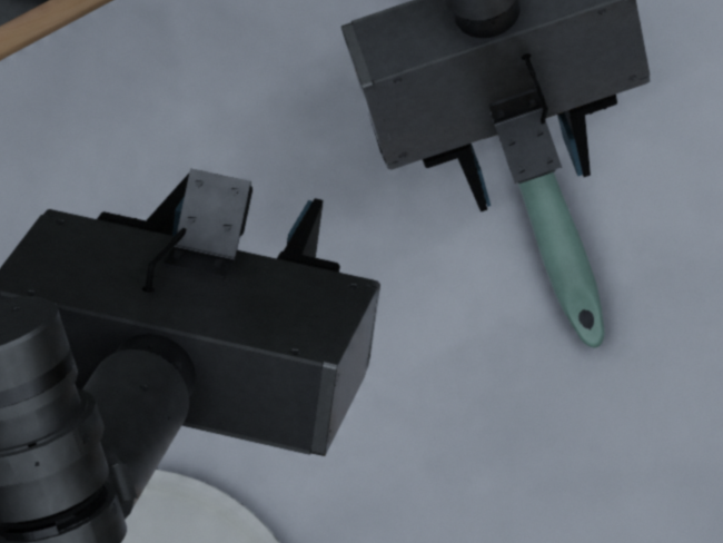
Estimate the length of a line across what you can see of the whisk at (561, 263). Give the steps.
True span ≈ 2.5 cm
Endpoints: (546, 269), (587, 255)
Apparent span = √((587 − 546)² + (269 − 255)²) = 43 px
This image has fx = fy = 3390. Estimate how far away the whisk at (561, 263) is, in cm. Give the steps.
Depth = focal length × true span ÷ apparent span = 3390 × 2.5 ÷ 43 = 197.1 cm
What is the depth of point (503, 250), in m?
1.987
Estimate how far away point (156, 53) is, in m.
2.014
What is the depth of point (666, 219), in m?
1.986
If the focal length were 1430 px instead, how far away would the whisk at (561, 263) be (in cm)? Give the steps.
Depth = focal length × true span ÷ apparent span = 1430 × 2.5 ÷ 43 = 83.1 cm
